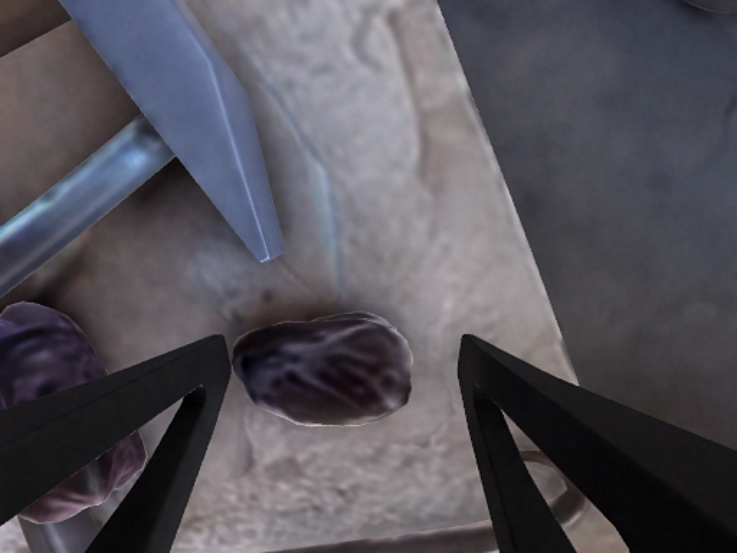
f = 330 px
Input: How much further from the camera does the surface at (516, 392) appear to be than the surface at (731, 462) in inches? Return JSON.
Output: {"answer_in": 1.0}
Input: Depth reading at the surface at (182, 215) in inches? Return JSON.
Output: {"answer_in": 4.1}
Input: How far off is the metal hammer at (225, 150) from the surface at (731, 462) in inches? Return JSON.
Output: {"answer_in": 3.9}
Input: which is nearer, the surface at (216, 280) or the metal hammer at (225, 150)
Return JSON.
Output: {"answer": "metal hammer at (225, 150)"}
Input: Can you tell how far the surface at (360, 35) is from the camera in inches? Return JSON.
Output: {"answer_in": 3.7}
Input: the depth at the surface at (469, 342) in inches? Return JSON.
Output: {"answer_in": 3.4}
